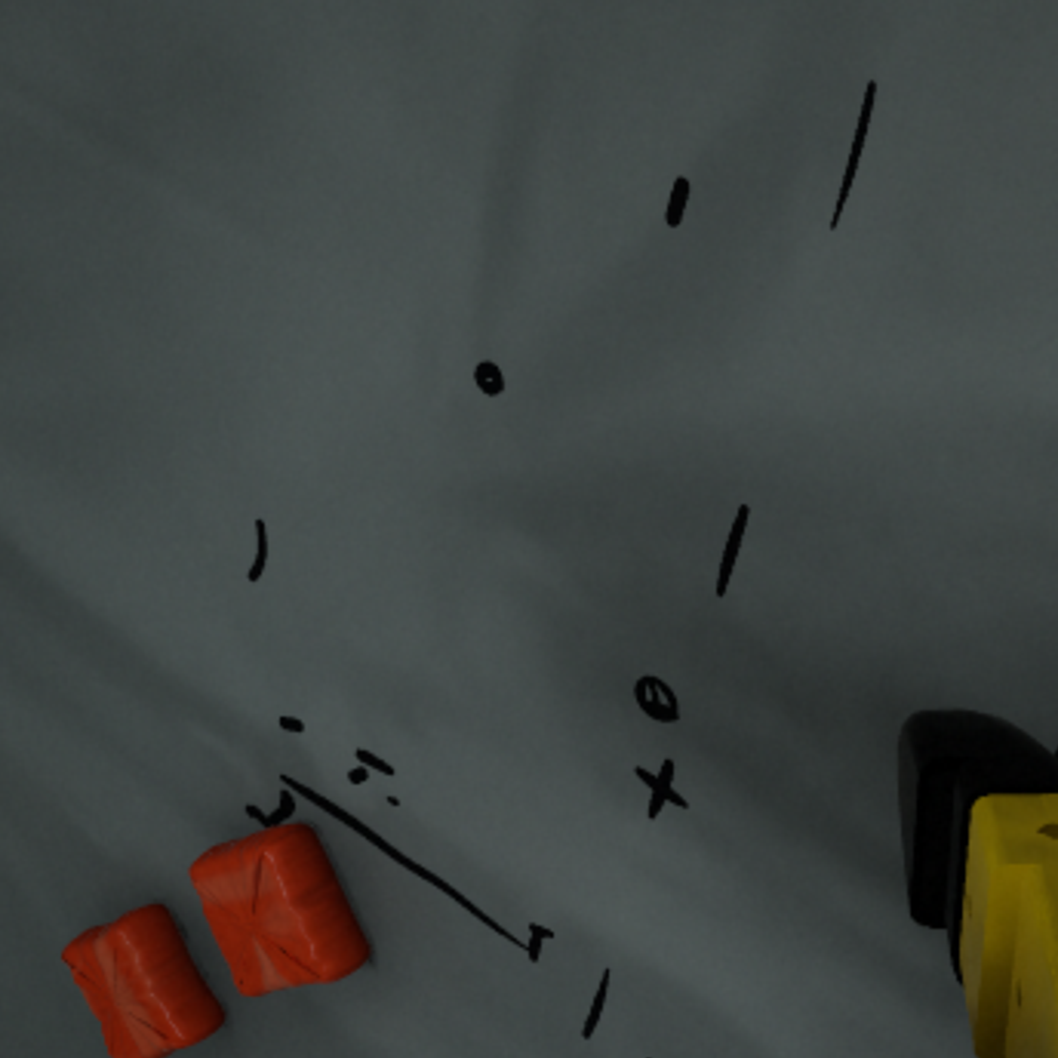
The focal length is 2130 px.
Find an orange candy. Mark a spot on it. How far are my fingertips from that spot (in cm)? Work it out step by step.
Where the fingertips would meet: pixel (681, 755), depth ≈ 12.9 cm
Orange candy: pixel (133, 961), depth ≈ 29.5 cm
Ahead = object depth - fingertip depth = 29.5 - 12.9 = 16.6 cm
Right of the fingertips ≈ -7.2 cm
Down from the fingertips ≈ 3.7 cm
Straight-line distance = √(ahead² + right² + down²) = √(16.6² + (-7.2)² + 3.7²) = 18.5 cm
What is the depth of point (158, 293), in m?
0.257
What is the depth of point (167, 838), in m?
0.295
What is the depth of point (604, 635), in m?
0.229
